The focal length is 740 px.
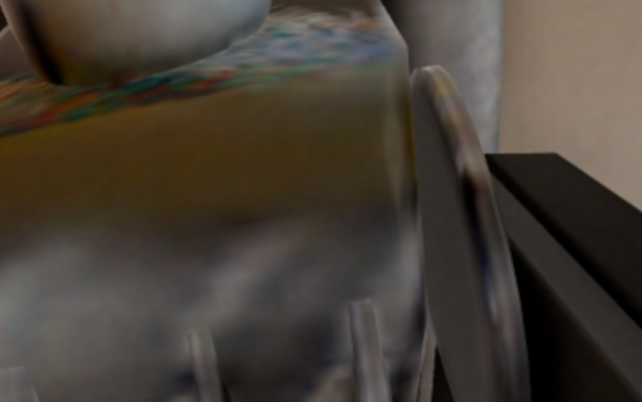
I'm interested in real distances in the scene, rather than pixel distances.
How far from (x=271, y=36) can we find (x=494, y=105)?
0.040 meters

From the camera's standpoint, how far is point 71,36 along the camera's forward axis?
3.9 centimetres

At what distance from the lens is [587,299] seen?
0.043 meters

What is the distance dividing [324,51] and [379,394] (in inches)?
0.74

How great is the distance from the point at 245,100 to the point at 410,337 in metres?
0.016

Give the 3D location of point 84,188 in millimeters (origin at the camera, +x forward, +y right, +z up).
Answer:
(38, -12, 1)

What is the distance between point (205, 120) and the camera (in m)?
0.037

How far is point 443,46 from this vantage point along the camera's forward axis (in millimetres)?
73

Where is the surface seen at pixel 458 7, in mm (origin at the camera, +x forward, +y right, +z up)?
(72, 13, 19)

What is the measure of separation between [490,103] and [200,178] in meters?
0.047

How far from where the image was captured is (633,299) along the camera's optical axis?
41 millimetres

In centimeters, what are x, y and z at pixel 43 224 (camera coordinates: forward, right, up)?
(3.8, -1.5, -0.1)

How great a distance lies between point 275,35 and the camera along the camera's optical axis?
43mm

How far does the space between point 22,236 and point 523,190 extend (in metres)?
0.036

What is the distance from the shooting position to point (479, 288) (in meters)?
0.042

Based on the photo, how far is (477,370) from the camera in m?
0.047

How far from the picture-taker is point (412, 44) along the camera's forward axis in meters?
0.073
